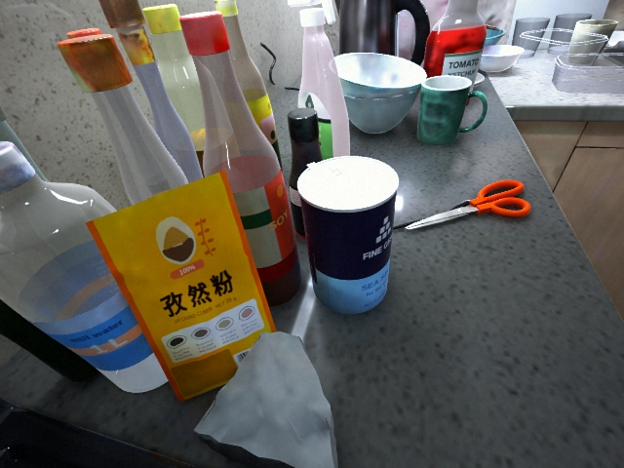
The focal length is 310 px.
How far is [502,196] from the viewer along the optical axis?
436 mm

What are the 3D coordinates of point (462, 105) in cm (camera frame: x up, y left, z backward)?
(22.6, -26.5, -54.1)

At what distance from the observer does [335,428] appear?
9.64 inches

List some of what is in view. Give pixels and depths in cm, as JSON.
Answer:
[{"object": "white bowl", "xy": [496, 59], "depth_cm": 84.8}, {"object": "light blue bowl", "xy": [358, 111], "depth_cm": 59.3}, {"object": "bottle", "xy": [106, 67], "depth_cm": 17.0}, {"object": "gray angular block", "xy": [253, 406], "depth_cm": 20.1}]

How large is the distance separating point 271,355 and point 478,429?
0.170 meters

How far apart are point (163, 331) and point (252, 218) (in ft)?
0.356

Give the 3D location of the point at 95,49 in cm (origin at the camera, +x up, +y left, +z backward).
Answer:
(9.8, 11.6, -16.4)

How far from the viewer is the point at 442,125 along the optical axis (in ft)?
1.831

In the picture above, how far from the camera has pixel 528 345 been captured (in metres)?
0.280

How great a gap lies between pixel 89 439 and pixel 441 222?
41.1 cm

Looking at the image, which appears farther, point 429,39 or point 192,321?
point 429,39

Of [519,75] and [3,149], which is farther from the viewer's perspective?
[519,75]

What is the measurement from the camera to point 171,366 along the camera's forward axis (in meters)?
0.249

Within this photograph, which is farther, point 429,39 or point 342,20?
point 342,20

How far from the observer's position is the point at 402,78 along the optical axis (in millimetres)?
654

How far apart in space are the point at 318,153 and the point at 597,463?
1.130 feet

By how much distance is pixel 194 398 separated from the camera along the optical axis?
0.273 m

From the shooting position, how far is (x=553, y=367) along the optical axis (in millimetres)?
264
